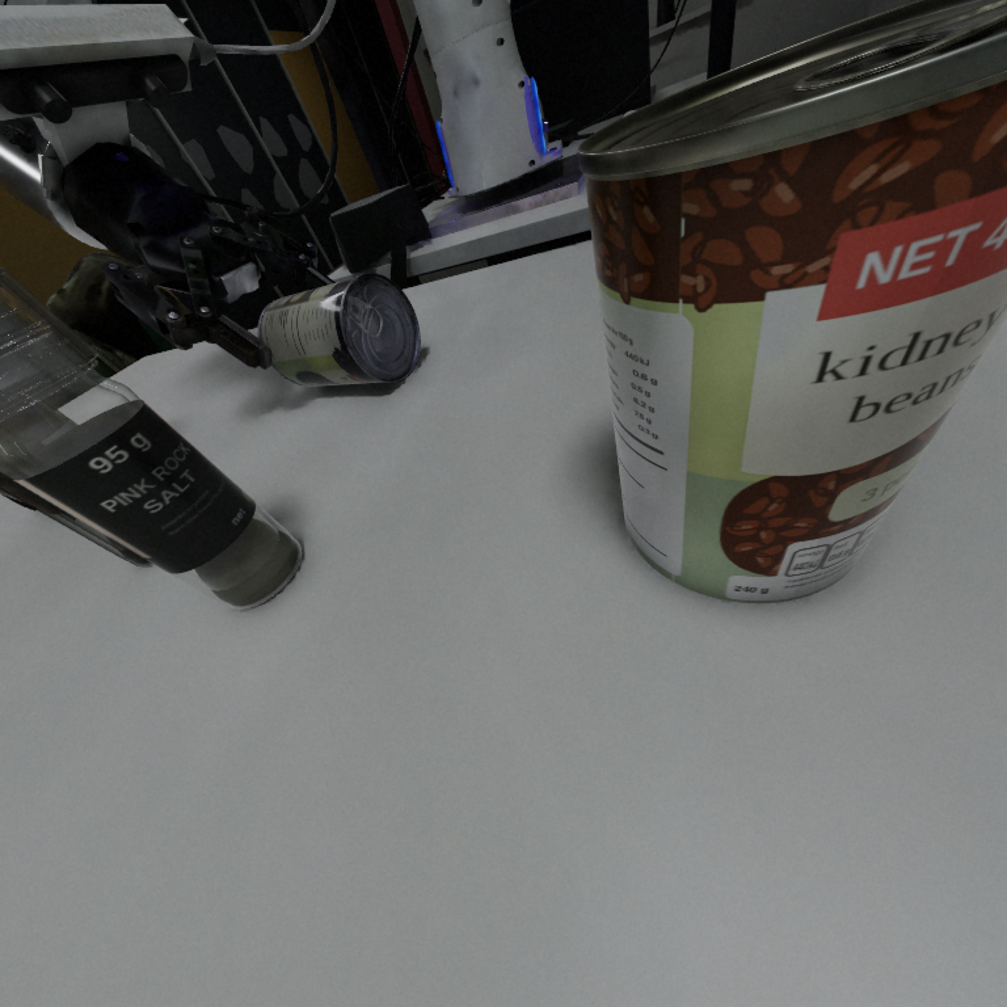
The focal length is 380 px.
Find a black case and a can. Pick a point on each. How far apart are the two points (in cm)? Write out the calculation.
Black case: at (370, 217), depth ≈ 53.8 cm
Can: at (299, 338), depth ≈ 28.0 cm
Gap in the image plane ≈ 28.7 cm
Depth gap = 53.8 - 28.0 = 25.8 cm
Straight-line distance = sqrt(gap in the image plane^2 + depth gap^2) = sqrt(28.7^2 + 25.8^2) = 38.6 cm
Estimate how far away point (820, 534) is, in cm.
8.9
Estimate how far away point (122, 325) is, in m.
1.29
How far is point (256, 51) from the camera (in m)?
0.29
